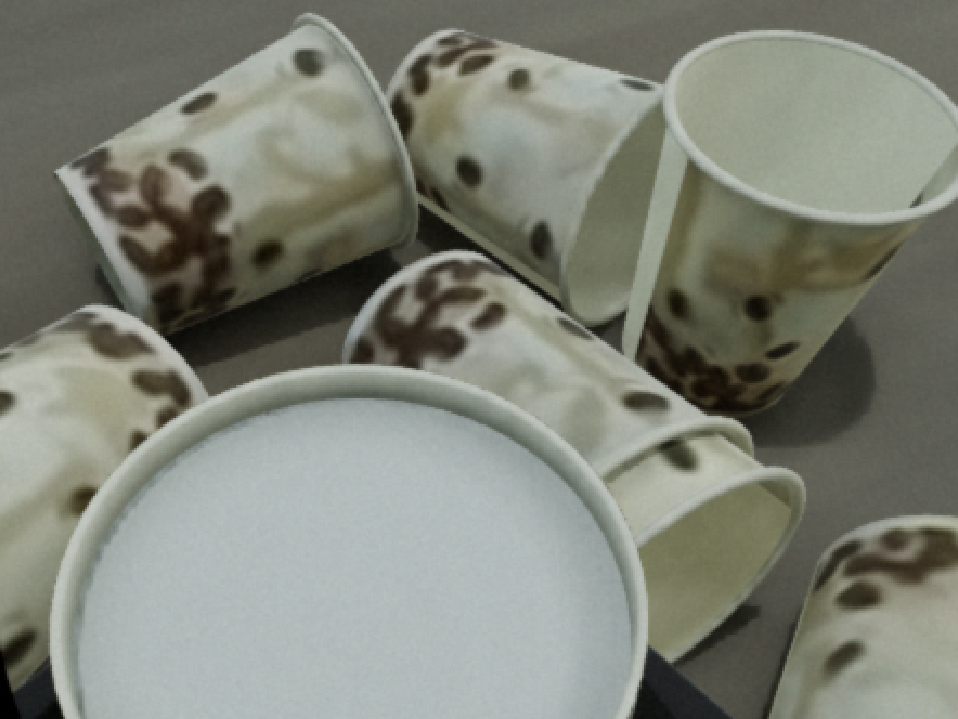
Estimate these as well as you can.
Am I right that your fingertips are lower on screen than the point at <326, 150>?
yes
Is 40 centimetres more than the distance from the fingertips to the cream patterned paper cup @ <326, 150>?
yes
